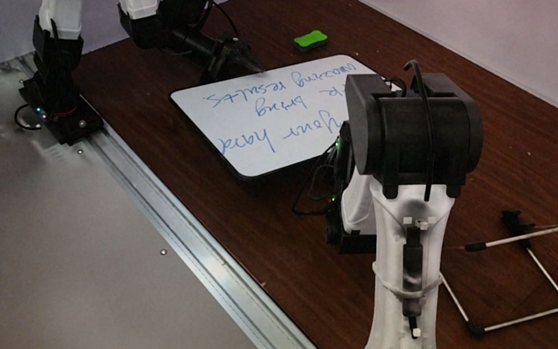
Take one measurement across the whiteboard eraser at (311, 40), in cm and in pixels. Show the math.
True size ≈ 7.6 cm
Endpoints: (294, 48), (326, 35)
Size in the image = √((326 − 294)² + (48 − 35)²) = 35 px
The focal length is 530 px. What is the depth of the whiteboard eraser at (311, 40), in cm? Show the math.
Distance = focal length × true size ÷ size in the image = 530 × 7.6 ÷ 35 = 115.1 cm
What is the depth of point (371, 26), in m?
1.237
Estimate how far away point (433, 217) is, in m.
0.432
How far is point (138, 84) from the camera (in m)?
1.063
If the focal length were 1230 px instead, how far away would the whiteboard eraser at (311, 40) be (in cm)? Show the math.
Distance = focal length × true size ÷ size in the image = 1230 × 7.6 ÷ 35 = 267.1 cm
